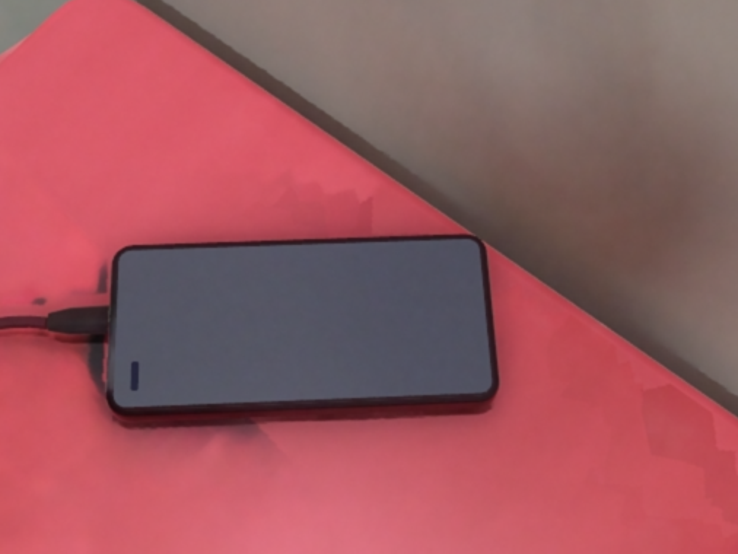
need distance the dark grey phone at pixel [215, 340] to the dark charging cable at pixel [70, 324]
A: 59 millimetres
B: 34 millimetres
A: 59 millimetres
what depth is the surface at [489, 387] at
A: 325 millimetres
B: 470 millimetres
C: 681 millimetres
B: 470 millimetres
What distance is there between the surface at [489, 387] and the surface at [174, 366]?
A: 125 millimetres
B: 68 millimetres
A: 125 millimetres
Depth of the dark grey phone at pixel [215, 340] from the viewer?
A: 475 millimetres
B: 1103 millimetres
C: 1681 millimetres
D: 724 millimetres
A: 475 millimetres
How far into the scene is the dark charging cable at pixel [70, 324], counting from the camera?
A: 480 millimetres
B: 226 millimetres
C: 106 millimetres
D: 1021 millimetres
A: 480 millimetres
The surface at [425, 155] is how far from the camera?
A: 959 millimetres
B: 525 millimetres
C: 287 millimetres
B: 525 millimetres
